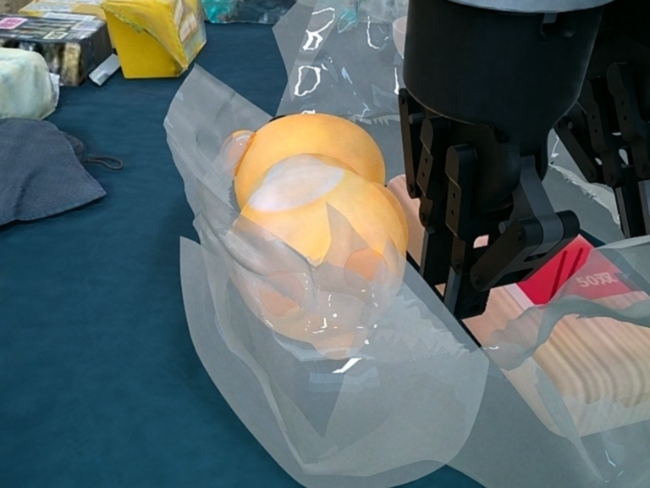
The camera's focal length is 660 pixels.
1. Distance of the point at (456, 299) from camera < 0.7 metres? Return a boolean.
true
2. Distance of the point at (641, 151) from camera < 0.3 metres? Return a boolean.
false
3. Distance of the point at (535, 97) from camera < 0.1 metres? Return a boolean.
false
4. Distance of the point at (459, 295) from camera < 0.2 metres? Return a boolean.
false
